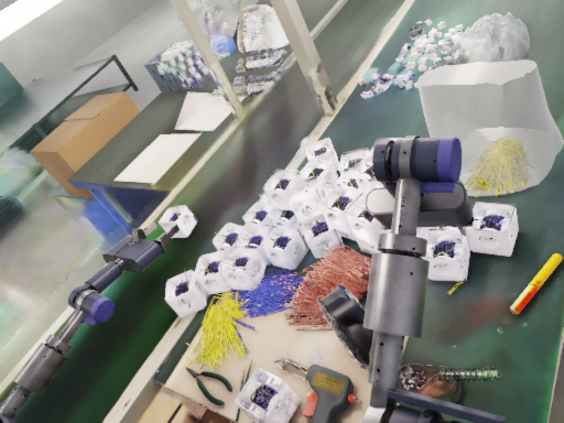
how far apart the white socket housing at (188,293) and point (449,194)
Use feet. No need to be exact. 2
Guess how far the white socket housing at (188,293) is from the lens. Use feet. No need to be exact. 4
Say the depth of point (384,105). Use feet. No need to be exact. 5
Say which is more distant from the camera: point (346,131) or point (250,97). point (250,97)
